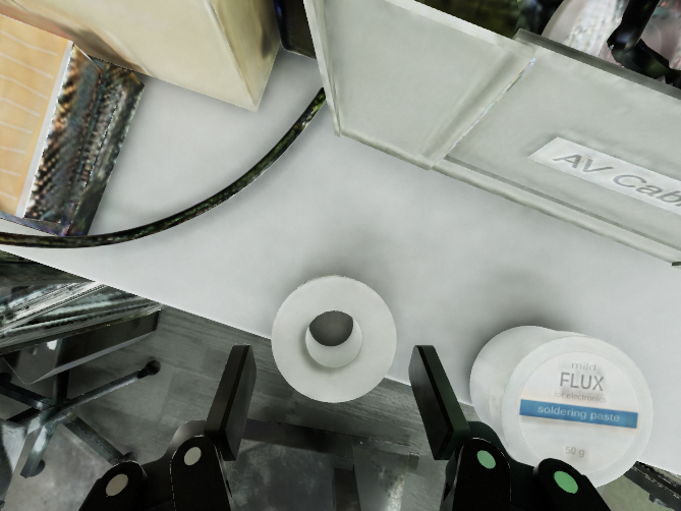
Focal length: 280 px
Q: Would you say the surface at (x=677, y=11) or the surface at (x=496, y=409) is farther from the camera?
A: surface at (x=496, y=409)
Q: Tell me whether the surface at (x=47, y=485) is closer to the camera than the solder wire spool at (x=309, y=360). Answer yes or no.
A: no
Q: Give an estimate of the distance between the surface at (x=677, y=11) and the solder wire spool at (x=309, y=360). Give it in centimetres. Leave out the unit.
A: 14.3
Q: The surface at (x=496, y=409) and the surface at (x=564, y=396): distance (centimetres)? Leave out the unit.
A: 2.8
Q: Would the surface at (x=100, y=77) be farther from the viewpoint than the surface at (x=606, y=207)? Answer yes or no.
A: yes
